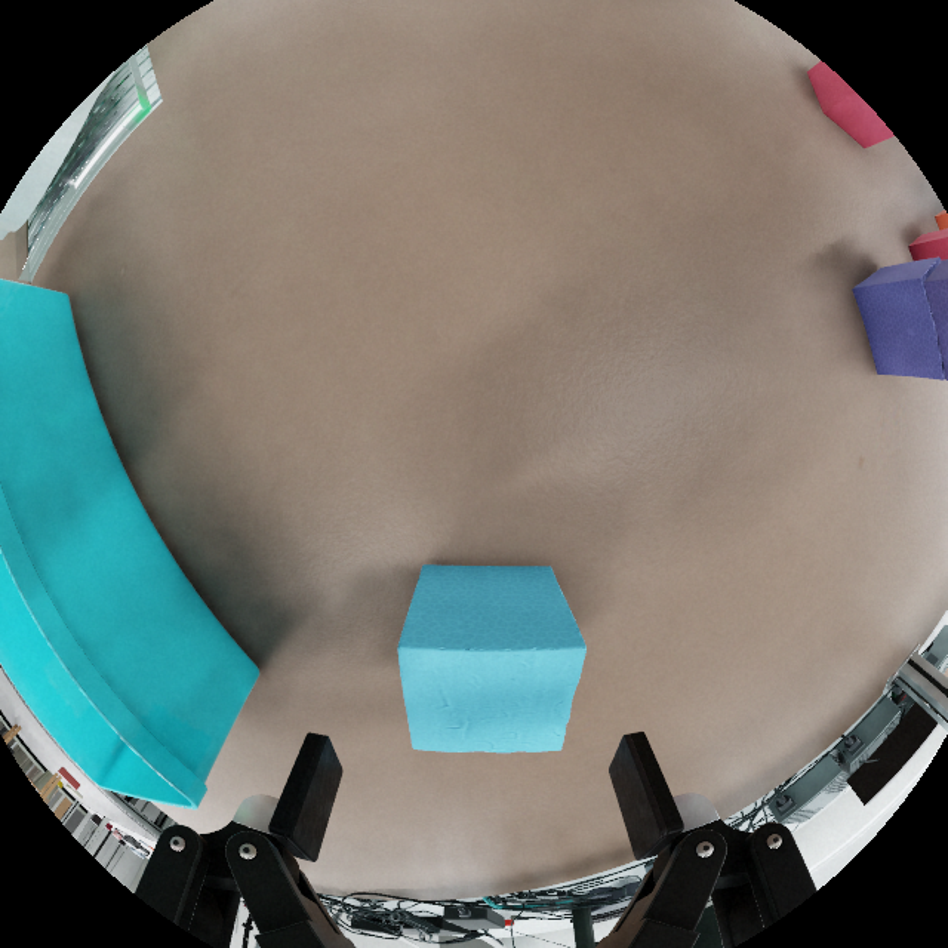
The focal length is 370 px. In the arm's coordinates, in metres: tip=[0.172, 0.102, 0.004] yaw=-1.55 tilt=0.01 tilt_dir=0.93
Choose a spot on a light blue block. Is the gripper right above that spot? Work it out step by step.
Light blue block: pixel (476, 633)
Where the gripper would land: (476, 703)
Gap right in the image ≈ 0.001 m
Gap up in the image ≈ 0.026 m
Image right, in the arm's axes = (cos(yaw), sin(yaw)) = (cos(-1.55), sin(-1.55)) = (0.021, -1.000)
Image up, in the arm's axes = (-sin(yaw), cos(yaw)) = (1.000, 0.021)
Move = gap right × image right + gap up × image up = 0.001 × (0.021, -1.000) + 0.026 × (1.000, 0.021) = (0.026, 0.000) m
Goal = tip + move = (0.172, 0.102) + (0.026, 0.000) = (0.198, 0.102) m
Distance to move = √(0.026² + 0.000²) = 0.026 m
Lined up (within 0.02 m)? 0.026 ≥ 0.02, so no
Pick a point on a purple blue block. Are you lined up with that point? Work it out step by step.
Purple blue block: pixel (877, 353)
Where the gripper would land: (476, 703)
Gap right in the image ≈ 0.262 m
Gap up in the image ≈ 0.151 m
Image right, in the arm's axes = (cos(yaw), sin(yaw)) = (cos(-1.55), sin(-1.55)) = (0.021, -1.000)
Image up, in the arm's axes = (-sin(yaw), cos(yaw)) = (1.000, 0.021)
Move = gap right × image right + gap up × image up = 0.262 × (0.021, -1.000) + 0.151 × (1.000, 0.021) = (0.157, -0.259) m
Goal = tip + move = (0.172, 0.102) + (0.157, -0.259) = (0.329, -0.157) m
Distance to move = √(0.157² + (-0.259)²) = 0.303 m
Lined up (within 0.02 m)? 0.303 ≥ 0.02, so no
